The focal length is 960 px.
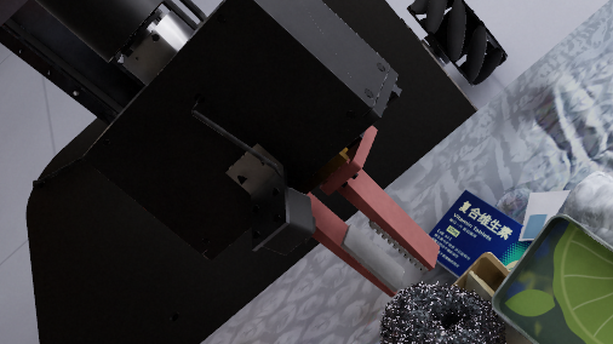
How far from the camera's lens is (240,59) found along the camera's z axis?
1.460 feet

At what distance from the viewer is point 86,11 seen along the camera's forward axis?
454 millimetres

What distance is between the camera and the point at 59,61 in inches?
44.11

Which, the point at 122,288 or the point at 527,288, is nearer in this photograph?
the point at 527,288

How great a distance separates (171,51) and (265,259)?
50.9 cm

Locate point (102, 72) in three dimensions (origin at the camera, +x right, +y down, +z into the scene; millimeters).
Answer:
(-241, -118, 1156)

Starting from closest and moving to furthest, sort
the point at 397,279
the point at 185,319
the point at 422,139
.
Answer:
the point at 397,279 → the point at 422,139 → the point at 185,319

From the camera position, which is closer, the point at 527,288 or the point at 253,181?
the point at 253,181

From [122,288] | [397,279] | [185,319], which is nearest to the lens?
[397,279]

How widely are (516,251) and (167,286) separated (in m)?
0.51

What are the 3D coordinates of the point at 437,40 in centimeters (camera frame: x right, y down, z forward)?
(17.9, -17.9, 130.1)

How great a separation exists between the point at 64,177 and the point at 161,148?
2.820 ft

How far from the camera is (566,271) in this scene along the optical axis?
53.1 cm

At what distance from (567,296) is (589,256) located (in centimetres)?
2.5

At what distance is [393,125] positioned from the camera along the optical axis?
94.3cm

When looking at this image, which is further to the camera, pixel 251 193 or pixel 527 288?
pixel 527 288

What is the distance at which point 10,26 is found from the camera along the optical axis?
106.9 centimetres

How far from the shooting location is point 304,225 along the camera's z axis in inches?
17.99

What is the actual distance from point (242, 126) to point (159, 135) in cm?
4.6

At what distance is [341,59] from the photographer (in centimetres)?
44.6

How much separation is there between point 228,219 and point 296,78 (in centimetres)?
9.7

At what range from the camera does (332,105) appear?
1.460 ft

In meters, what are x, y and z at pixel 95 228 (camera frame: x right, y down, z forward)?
(-0.257, 0.069, 1.187)
